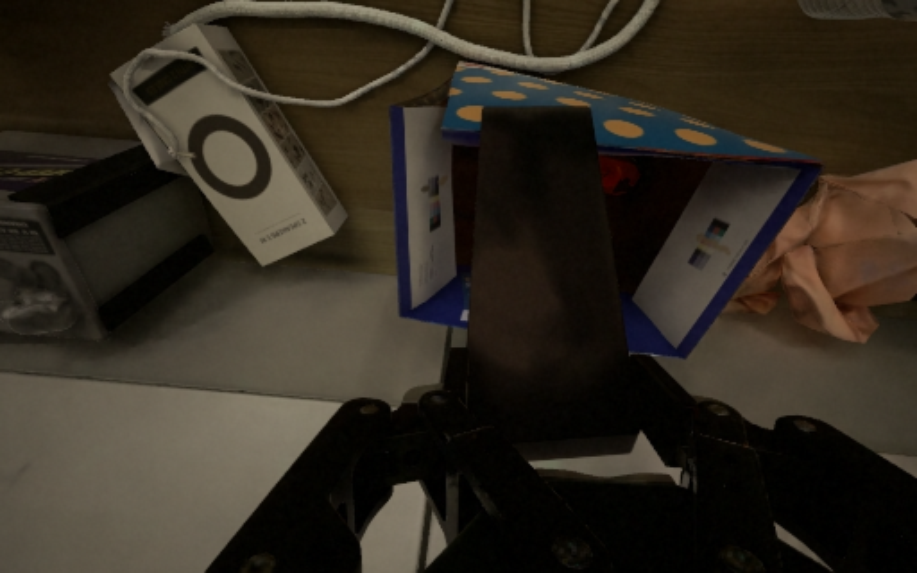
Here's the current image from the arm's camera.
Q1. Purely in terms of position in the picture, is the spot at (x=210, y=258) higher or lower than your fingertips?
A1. higher

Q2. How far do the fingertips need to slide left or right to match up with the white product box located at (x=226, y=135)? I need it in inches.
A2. left: 11.4 inches

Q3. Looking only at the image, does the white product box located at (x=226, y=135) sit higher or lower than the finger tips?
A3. higher

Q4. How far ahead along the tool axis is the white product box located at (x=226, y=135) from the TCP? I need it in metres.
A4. approx. 0.303 metres

